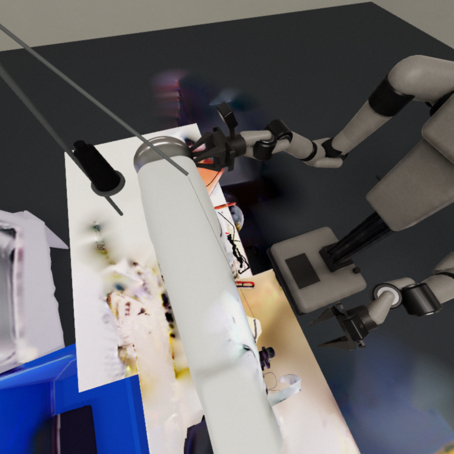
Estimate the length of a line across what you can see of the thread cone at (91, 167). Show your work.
Physical size ~ 5.9 cm
Endpoints: (85, 173), (103, 157)
Size in pixels = sqrt((103 - 85)**2 + (173 - 157)**2) = 24 px
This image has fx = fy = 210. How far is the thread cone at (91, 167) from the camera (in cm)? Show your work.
Depth = focal length * physical size / size in pixels = 210 * 5.9 / 24 = 51.6 cm
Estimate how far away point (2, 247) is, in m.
1.107
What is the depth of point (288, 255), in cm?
138.8
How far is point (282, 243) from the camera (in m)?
1.429
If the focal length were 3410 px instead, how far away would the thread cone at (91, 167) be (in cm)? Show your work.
Depth = focal length * physical size / size in pixels = 3410 * 5.9 / 24 = 838.3 cm
